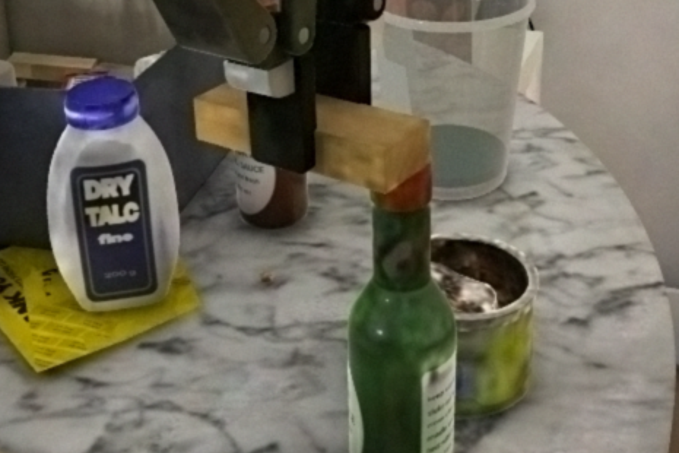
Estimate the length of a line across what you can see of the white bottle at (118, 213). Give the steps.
Physical span ≈ 7.3 cm
Edges: (48, 222), (177, 206)
Span in pixels = √((177 − 48)² + (222 − 206)²) = 130 px
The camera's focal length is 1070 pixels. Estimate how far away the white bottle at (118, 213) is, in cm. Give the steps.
Depth = focal length × physical span ÷ span in pixels = 1070 × 7.3 ÷ 130 = 60.1 cm
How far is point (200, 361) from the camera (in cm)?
60.2
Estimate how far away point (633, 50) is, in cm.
155.9
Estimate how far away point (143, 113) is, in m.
0.674
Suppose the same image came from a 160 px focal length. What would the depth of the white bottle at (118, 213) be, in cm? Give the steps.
Depth = focal length × physical span ÷ span in pixels = 160 × 7.3 ÷ 130 = 9.0 cm
